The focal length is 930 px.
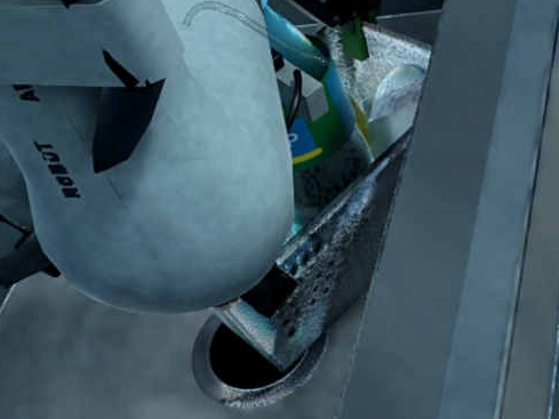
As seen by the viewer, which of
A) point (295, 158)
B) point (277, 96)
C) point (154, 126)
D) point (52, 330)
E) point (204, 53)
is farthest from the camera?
point (52, 330)

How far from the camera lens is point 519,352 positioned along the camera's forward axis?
254 millimetres

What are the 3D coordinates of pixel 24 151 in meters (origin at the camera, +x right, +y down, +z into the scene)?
(-0.076, -0.017, 0.277)

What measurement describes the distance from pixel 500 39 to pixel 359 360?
0.448 ft

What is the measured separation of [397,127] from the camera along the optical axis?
71.6 centimetres

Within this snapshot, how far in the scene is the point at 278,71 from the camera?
51.3 centimetres

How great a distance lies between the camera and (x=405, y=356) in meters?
0.260

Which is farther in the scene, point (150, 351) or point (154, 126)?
point (150, 351)

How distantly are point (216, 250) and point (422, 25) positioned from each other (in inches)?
26.06

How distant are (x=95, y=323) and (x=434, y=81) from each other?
53.9cm

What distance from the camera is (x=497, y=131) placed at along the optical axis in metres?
0.303

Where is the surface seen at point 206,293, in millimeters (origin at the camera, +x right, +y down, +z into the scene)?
(-26, 30, 329)

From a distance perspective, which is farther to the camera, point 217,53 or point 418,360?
point 217,53

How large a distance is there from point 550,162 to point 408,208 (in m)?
0.049

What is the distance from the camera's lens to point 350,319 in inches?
28.15

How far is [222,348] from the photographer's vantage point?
737 millimetres

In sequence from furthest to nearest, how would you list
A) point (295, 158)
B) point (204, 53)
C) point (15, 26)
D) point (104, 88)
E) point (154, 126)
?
point (295, 158) → point (204, 53) → point (154, 126) → point (104, 88) → point (15, 26)

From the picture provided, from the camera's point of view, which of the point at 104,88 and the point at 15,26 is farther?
the point at 104,88

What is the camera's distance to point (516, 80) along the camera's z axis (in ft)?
1.027

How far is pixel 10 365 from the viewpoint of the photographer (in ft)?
2.642

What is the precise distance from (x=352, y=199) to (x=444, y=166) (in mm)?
349

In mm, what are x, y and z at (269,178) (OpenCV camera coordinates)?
(-3, -10, 313)

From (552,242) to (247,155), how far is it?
4.05 inches
